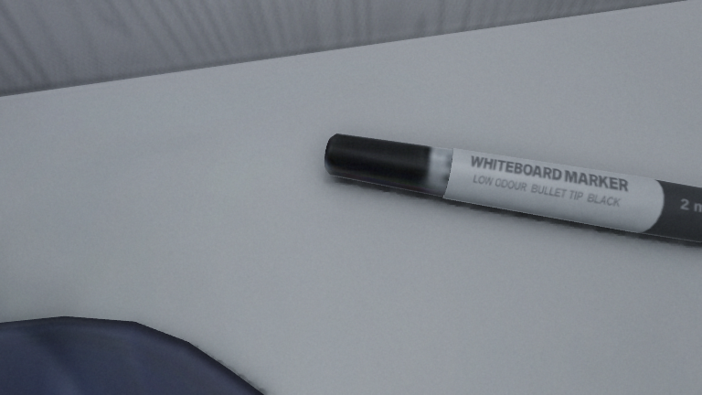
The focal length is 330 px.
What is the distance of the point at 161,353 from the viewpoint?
0.302ft

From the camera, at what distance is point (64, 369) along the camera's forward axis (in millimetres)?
91

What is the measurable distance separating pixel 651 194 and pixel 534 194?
0.109 feet

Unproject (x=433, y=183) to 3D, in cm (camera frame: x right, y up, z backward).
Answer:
(2.9, 0.5, -11.3)

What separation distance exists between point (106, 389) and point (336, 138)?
0.327 feet

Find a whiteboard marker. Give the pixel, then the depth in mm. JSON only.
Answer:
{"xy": [588, 197], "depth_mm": 103}

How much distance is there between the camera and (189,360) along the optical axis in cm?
9.1

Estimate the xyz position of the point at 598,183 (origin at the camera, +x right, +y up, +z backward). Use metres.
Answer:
(0.078, 0.004, -0.103)

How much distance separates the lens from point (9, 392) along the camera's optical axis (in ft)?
0.288

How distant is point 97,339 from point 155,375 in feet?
0.075

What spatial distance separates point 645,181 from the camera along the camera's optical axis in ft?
0.339

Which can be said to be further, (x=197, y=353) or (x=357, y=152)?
(x=357, y=152)

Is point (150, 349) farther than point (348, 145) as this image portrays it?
No

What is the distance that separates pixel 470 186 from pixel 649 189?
0.173 feet

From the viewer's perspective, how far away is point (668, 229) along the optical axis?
0.334 ft

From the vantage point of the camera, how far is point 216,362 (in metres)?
0.090

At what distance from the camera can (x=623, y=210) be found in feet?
0.335
